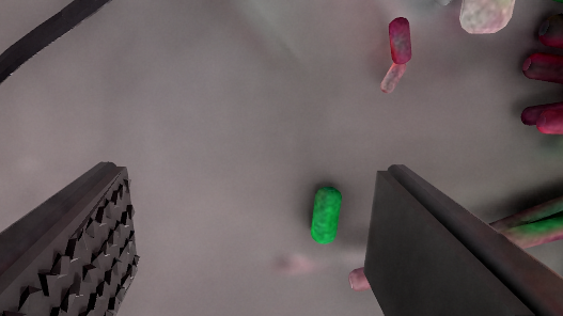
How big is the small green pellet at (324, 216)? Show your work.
Physical size ≈ 2.1 cm
Edge pixels: (321, 243), (329, 187)
Apparent size = √((329 - 321)² + (243 - 187)²) = 57 px
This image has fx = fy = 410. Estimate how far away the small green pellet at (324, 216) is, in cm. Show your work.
Depth = focal length × physical size / apparent size = 410 × 2.1 / 57 = 15.1 cm
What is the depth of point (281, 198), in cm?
15.2
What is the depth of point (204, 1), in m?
0.125
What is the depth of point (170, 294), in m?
0.166
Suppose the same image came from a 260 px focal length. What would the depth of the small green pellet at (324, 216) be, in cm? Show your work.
Depth = focal length × physical size / apparent size = 260 × 2.1 / 57 = 9.6 cm
